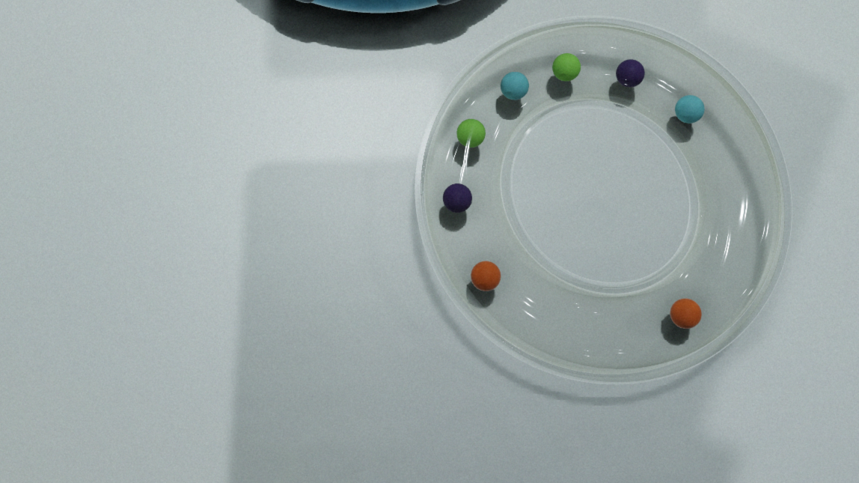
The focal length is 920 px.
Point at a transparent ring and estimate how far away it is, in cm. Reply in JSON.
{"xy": [565, 328], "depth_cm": 18.6}
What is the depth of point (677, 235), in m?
0.22
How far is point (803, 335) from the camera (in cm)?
21.1
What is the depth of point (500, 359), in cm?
20.5
